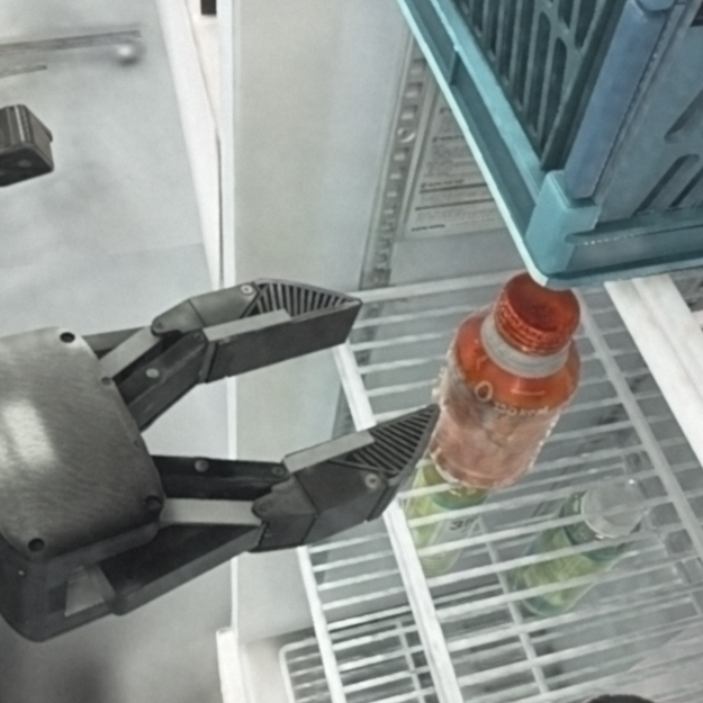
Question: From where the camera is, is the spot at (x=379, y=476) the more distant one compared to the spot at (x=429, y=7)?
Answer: yes

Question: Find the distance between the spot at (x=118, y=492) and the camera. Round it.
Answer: 0.25 m

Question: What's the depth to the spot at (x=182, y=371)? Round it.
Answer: 0.31 m

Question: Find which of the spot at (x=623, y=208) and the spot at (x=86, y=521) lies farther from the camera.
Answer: the spot at (x=86, y=521)

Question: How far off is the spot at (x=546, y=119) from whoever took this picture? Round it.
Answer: 0.19 m

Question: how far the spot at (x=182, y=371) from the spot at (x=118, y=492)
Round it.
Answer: 0.07 m

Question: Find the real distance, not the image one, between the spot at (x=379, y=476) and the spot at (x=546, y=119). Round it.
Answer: 0.15 m

